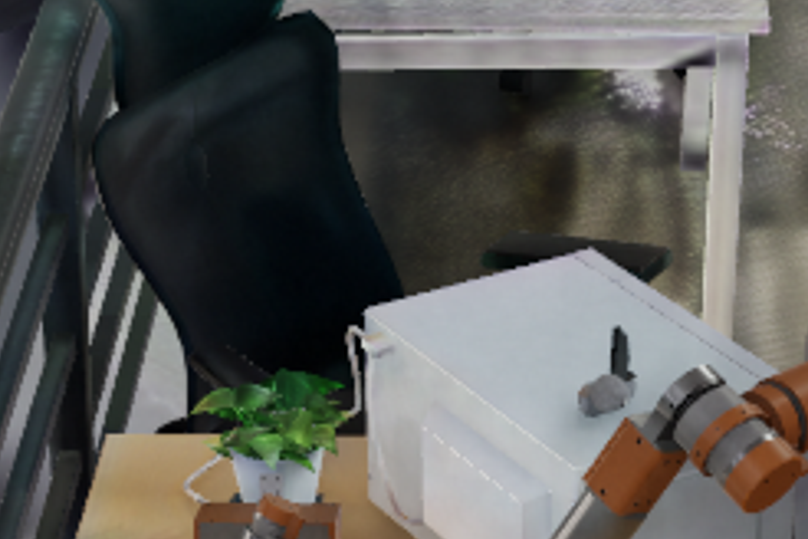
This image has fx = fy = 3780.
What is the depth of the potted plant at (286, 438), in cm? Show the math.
Real span ≈ 14.5 cm
Endpoints: (230, 457), (347, 418)
Apparent span = √((347 - 230)² + (457 - 418)²) = 123 px
Distance = focal length × real span / apparent span = 3780 × 14.5 / 123 = 445.6 cm
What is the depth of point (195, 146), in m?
5.253
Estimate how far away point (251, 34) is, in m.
5.253
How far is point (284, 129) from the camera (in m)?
5.351
